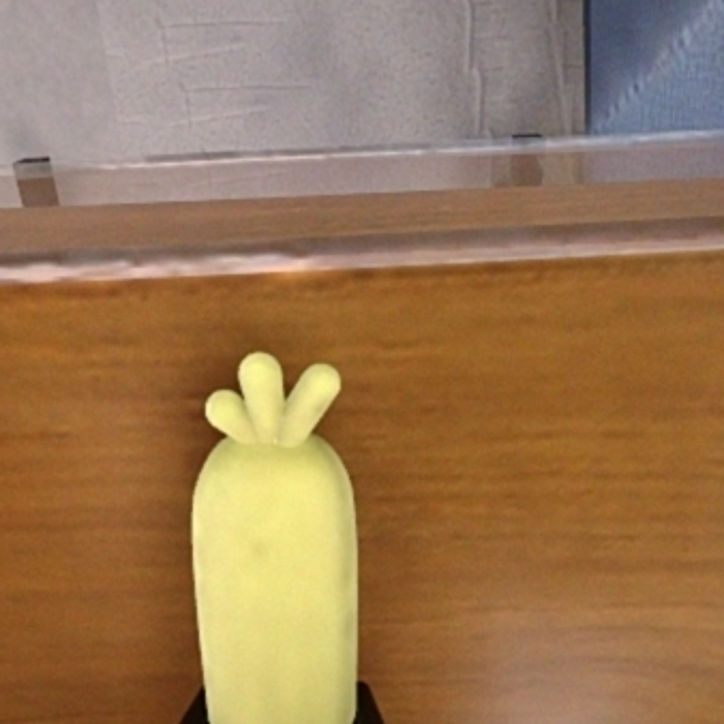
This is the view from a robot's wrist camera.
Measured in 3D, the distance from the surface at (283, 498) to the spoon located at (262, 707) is 3.0 cm.
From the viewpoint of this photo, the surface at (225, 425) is 7.6 cm away.
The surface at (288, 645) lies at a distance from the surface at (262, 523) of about 1.7 cm.
